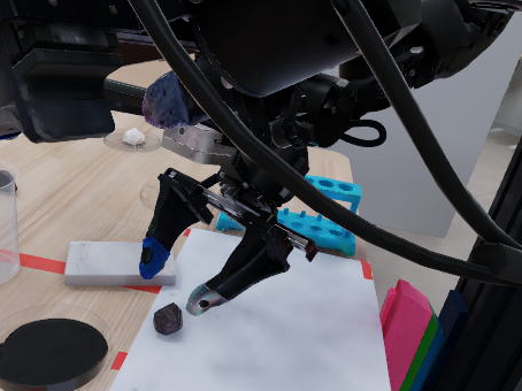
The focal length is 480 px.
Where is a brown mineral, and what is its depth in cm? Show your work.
Position in the image: (173, 319)
Opposite edges: (154, 327), (181, 313)
Span in the image = √((181 - 154)² + (327 - 313)²) = 30 px
Actual span ≈ 2.5 cm
Depth = focal length × actual span / span in the image = 480 × 2.5 / 30 = 40.0 cm
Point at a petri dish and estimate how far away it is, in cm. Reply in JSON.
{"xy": [46, 350], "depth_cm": 36.1}
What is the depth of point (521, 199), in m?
0.359
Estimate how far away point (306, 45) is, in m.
0.143
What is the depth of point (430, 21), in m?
0.422
